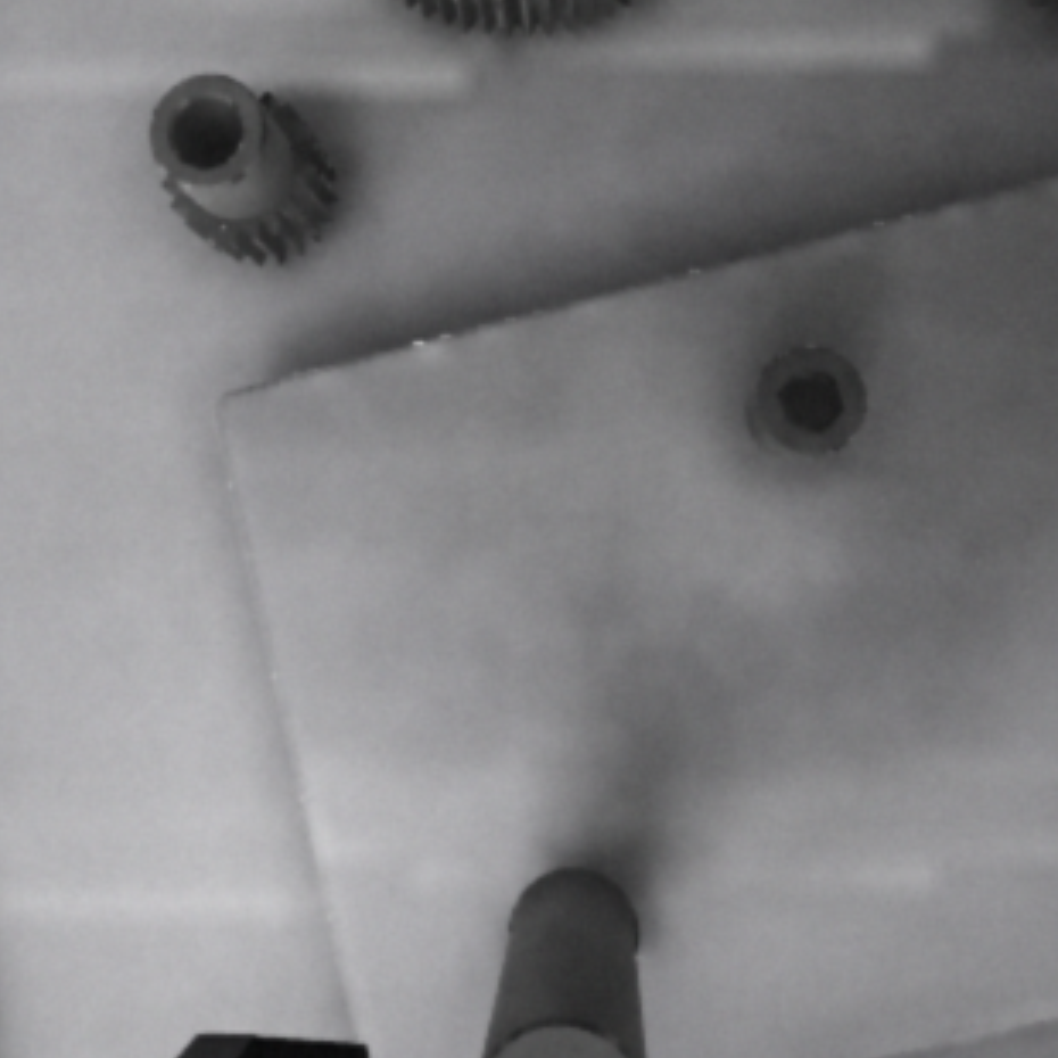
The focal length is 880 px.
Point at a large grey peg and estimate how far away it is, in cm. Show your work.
Position in the image: (575, 1018)
Opposite edges: (488, 1034), (644, 1034)
Apparent size = 644 - 488 = 156 px
Physical size ~ 1.5 cm
Depth = focal length * physical size / apparent size = 880 * 1.5 / 156 = 8.5 cm
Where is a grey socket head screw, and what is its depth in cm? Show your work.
Position in the image: (807, 414)
Opposite edges: (763, 450), (849, 363)
Apparent size = sqrt((849 - 763)**2 + (450 - 363)**2) = 122 px
Physical size ~ 1.4 cm
Depth = focal length * physical size / apparent size = 880 * 1.4 / 122 = 10.1 cm
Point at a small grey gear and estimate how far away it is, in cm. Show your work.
Position in the image: (240, 196)
Opposite edges: (181, 216), (301, 119)
Apparent size = sqrt((301 - 181)**2 + (216 - 119)**2) = 154 px
Physical size ~ 2.2 cm
Depth = focal length * physical size / apparent size = 880 * 2.2 / 154 = 12.6 cm
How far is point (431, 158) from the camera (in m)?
0.134
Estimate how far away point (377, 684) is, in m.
0.117
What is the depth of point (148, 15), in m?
0.137
